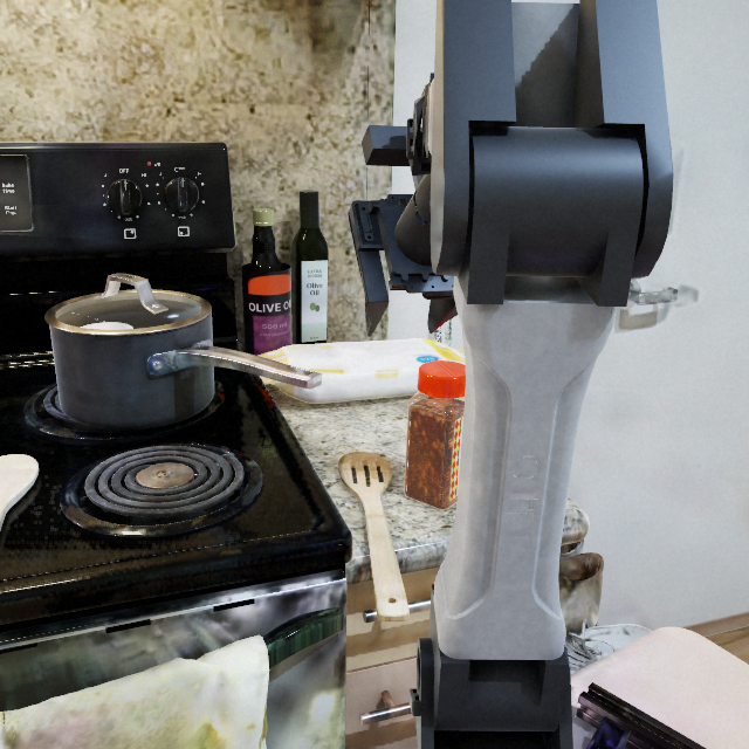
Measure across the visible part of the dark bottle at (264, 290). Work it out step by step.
True span ≈ 7.2 cm
Opposite edges: (242, 291), (291, 289)
Apparent span = √((291 - 242)² + (291 - 289)²) = 49 px
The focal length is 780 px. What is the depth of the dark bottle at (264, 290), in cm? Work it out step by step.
Depth = focal length × true span / apparent span = 780 × 7.2 / 49 = 114.6 cm
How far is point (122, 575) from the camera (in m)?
0.60
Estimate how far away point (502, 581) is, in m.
0.38
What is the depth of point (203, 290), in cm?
113.5
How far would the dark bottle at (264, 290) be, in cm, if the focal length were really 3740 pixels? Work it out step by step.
Depth = focal length × true span / apparent span = 3740 × 7.2 / 49 = 549.6 cm
